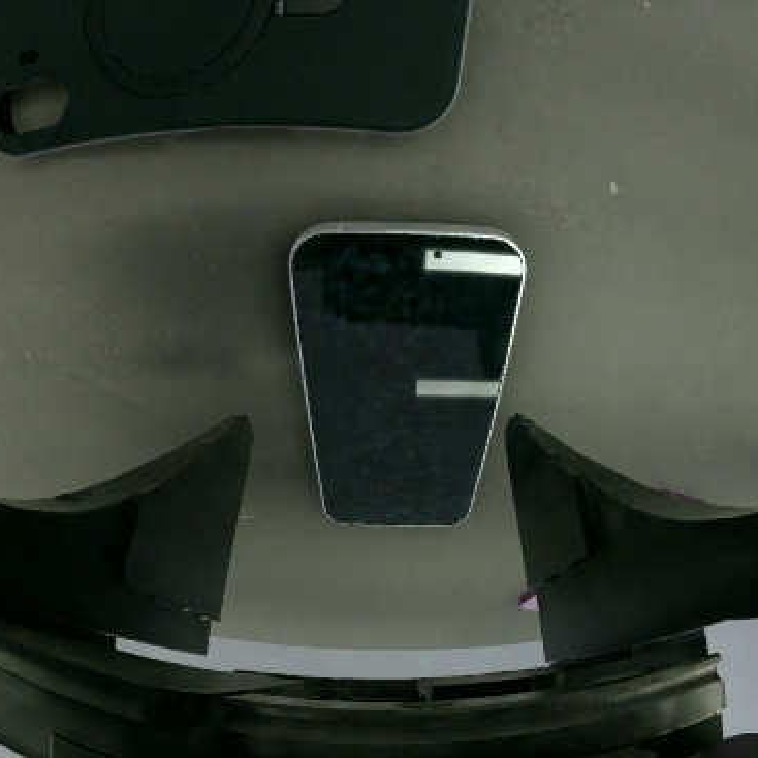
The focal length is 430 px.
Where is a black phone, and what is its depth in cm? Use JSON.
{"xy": [430, 306], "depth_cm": 13.1}
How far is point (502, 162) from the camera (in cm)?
11.2
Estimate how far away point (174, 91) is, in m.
0.085
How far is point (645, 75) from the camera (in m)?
0.089
